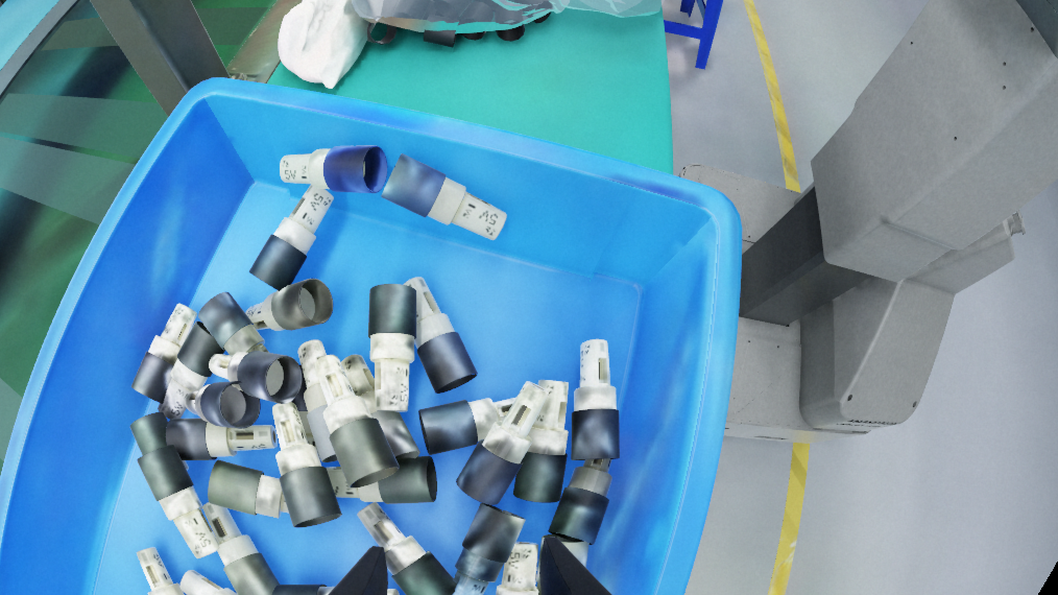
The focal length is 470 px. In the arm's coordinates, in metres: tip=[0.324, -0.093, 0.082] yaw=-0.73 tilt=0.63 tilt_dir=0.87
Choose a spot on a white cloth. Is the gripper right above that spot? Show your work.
White cloth: pixel (311, 47)
Going straight down, the gripper lands at: (469, 509)
Error right in the picture ≈ -0.113 m
Error up in the picture ≈ 0.294 m
Picture right, in the arm's axes = (cos(yaw), sin(yaw)) = (cos(-0.73), sin(-0.73)) = (0.745, -0.667)
Picture up, in the arm's axes = (-sin(yaw), cos(yaw)) = (0.667, 0.745)
Move = error right × picture right + error up × picture up = -0.113 × (0.745, -0.667) + 0.294 × (0.667, 0.745) = (0.112, 0.294) m
Goal = tip + move = (0.324, -0.093) + (0.112, 0.294) = (0.436, 0.201) m
Length of the move = √(0.112² + 0.294²) = 0.315 m
Lined up (within 0.02 m)? 0.315 ≥ 0.02, so no
